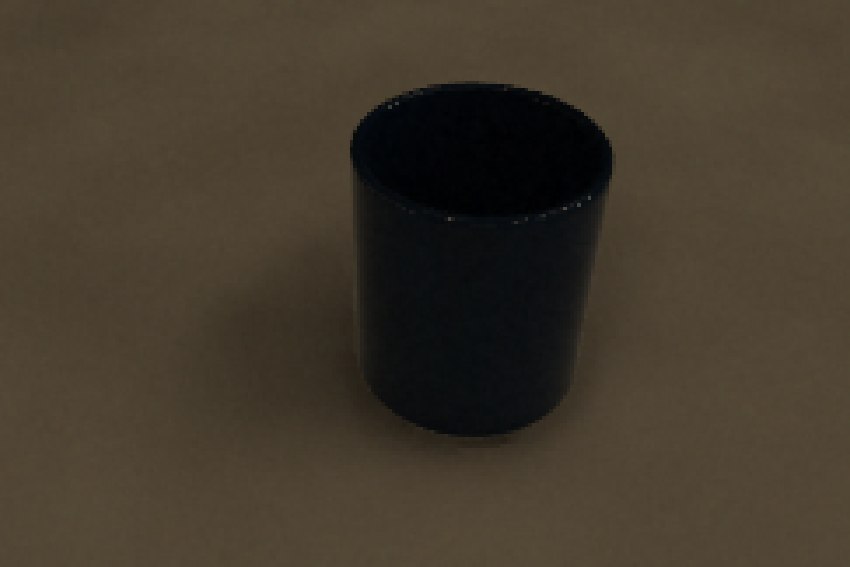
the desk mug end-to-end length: 118 millimetres
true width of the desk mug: 75 millimetres
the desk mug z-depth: 315 millimetres
